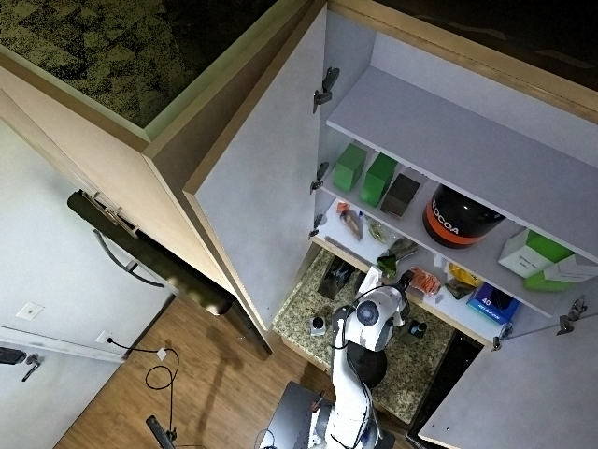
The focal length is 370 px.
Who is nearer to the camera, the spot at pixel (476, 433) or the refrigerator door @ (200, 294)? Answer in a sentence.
It's the spot at pixel (476, 433).
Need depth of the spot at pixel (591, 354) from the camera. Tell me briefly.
About 749 millimetres from the camera.
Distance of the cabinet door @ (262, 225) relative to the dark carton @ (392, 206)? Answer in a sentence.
The distance is about 508 millimetres.
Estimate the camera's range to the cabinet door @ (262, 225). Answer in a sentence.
I'd say 784 millimetres.
